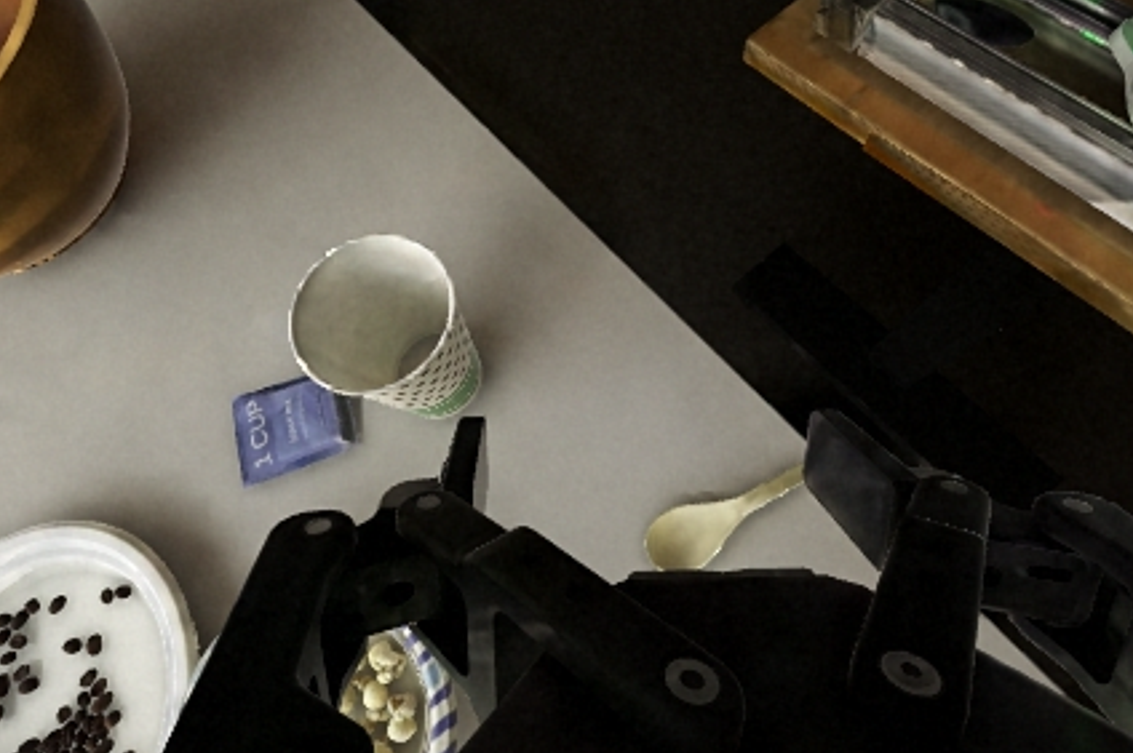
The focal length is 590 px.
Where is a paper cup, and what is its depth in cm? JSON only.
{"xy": [364, 335], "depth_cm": 36.7}
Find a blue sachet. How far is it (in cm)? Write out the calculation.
Position in the image: (311, 425)
Edge pixels: (236, 443), (349, 407)
Apparent size = √((349 − 236)² + (443 − 407)²) = 119 px
True size ≈ 8.1 cm
Depth = focal length × true size / apparent size = 590 × 8.1 / 119 = 40.2 cm
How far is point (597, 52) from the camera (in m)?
1.588
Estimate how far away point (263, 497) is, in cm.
39.3
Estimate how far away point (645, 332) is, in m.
0.401
